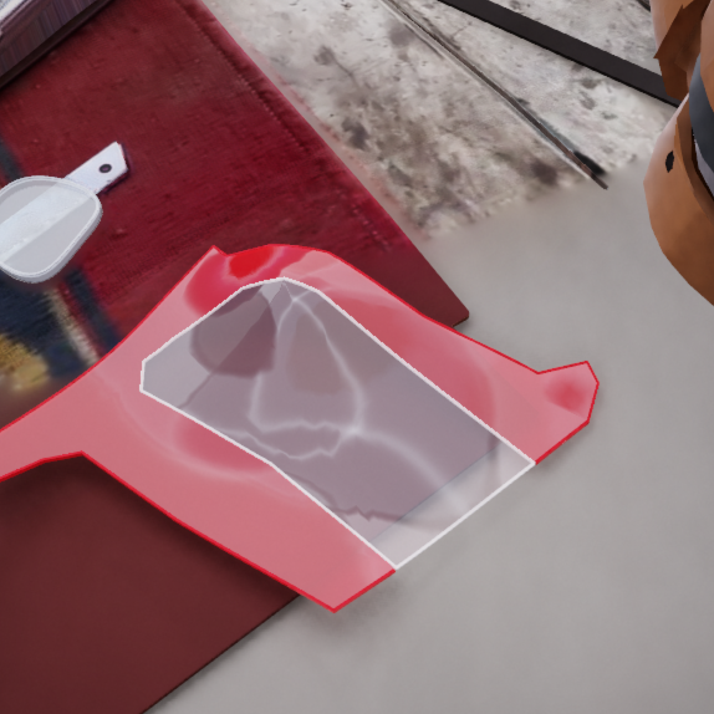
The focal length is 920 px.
Q1. Range to the red plastic cover near (358, 435)? Answer in a sentence.
A1. The distance from the camera to the red plastic cover near (358, 435) is 341 millimeters.

Q2. The silver cutter blade near (111, 157) is how far from the camera? Answer in a sentence.
A2. The silver cutter blade near (111, 157) is at a depth of 430 millimeters.

Q3. i need the depth for the point at (214, 182)
Answer in a sentence.
A3. The distance between the lens and the point at (214, 182) is 422 millimeters.

Q4. What is the distance between the camera and the point at (200, 82)? Answer in a sentence.
A4. The camera sees the point at (200, 82) at a depth of 460 millimeters.

Q5. How far does the camera sit from the point at (189, 270)? Answer in a sentence.
A5. The z-distance from the camera to the point at (189, 270) is 387 millimeters.

Q6. Could you estimate how much farther the point at (197, 167) is from the camera than the point at (708, 269)? Answer in a sentence.
A6. Subtracting the depth of the point at (708, 269) from that of the point at (197, 167) gives 247 millimeters.

Q7. From the camera, how far is the point at (367, 229)? Answer in a sentence.
A7. The camera's distance to the point at (367, 229) comes out to 402 millimeters.

Q8. Give me the depth of the point at (233, 102). Answer in a sentence.
A8. The image puts the point at (233, 102) at a depth of 451 millimeters.

